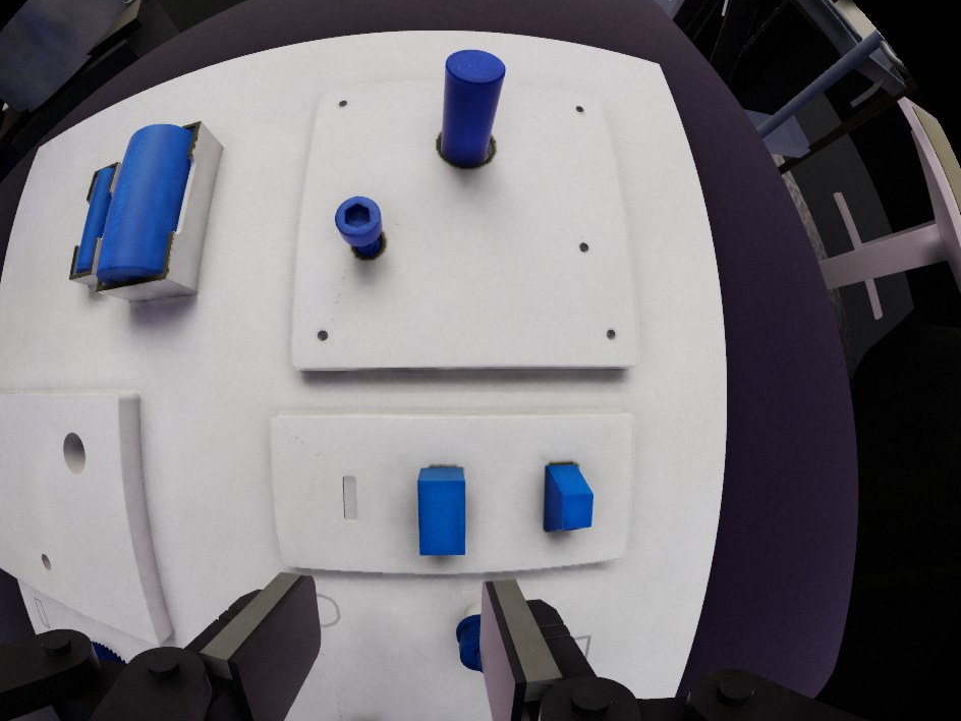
Tell me the sideways distance I'd have to cover to line up with the point at <771, 185>. Answer in inches. Round it. right: 7 inches
What is the forward (approach-axis) distance from the jaw tips to the blue rectangular plug seen at <447, 508> in inches? Round it. ~1 inch
Tell me the sideways offset of the large blue cylinder seen at <144, 238> relative to the end effector. Answer in inches. Round it. left: 3 inches
Looking through the gripper camera, what's the vertical distance between the gripper's aim line and the blue cylinder seen at <472, 125> in inches? Round it. up: 5 inches
Check whether the blue small block seen at <574, 494> sits less than 3 inches away from the jaw tips. (Y/N) Y
Would a 1.1 inches advance of the TCP along its approach vector fall short of the blue cylinder seen at <472, 125>? (Y/N) N
